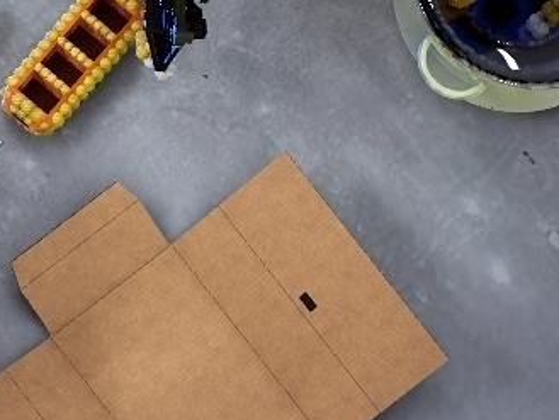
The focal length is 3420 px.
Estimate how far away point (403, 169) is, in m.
3.48
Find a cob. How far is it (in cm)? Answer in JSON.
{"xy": [50, 101], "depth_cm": 345.2}
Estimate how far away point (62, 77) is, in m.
3.46
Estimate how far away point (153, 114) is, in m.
3.47
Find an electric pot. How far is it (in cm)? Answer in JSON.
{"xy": [454, 85], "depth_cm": 343.6}
